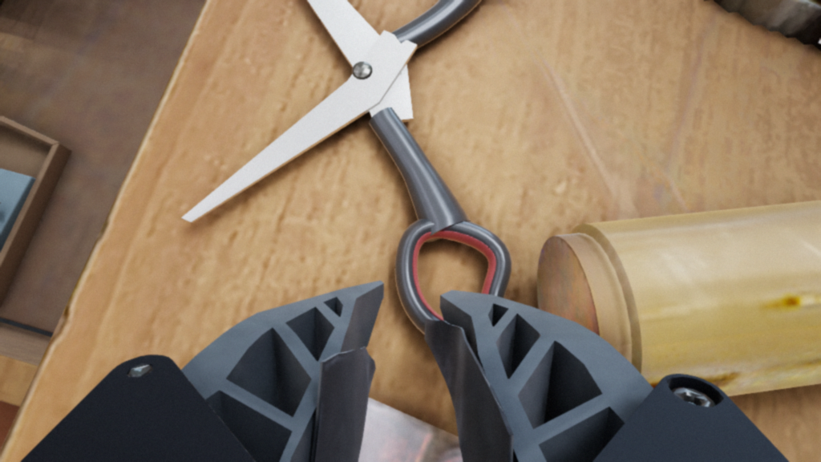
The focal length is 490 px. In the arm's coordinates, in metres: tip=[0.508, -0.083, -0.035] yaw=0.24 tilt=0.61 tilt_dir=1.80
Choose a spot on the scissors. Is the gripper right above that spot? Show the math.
Scissors: at (370, 70)
Going straight down, the gripper lands at: (409, 324)
Error right in the image ≈ -0.016 m
Error up in the image ≈ 0.079 m
Image right, in the arm's axes = (cos(yaw), sin(yaw)) = (cos(0.24), sin(0.24)) = (0.971, 0.238)
Image up, in the arm's axes = (-sin(yaw), cos(yaw)) = (-0.238, 0.971)
Move = error right × image right + error up × image up = -0.016 × (0.971, 0.238) + 0.079 × (-0.238, 0.971) = (-0.034, 0.073) m
New position = tip + move = (0.508, -0.083) + (-0.034, 0.073) = (0.474, -0.010) m
Length of the move = √((-0.034)² + 0.073²) = 0.081 m
Lined up (within 0.02 m)? 0.081 ≥ 0.02, so no
